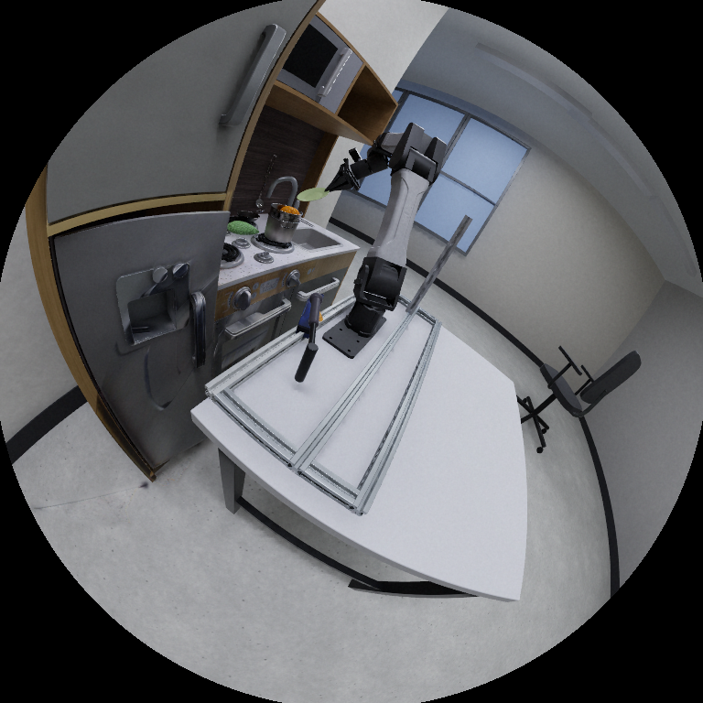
Estimate the distance between the camera and the gray fridge door at (141,320). 31.5 cm
Next, the distance between the spot at pixel (101,448) and the gray fridge door at (141,320). 65.0 cm
Roughly how much farther back than the spot at pixel (158,167) is the spot at pixel (273,173)? 54.3 cm
I'd like the distance from the camera to the spot at pixel (492,465). 37.8 cm
From where the camera is, is the spot at pixel (394,178) the more distant one compared to the spot at pixel (188,135)? Write 1 for yes and 0 for no. 1
How far away does the spot at pixel (186,560) sit from the point where this was shot? 41.4 cm
What's the z-distance of the spot at pixel (101,448) from the camera? 48.3 cm
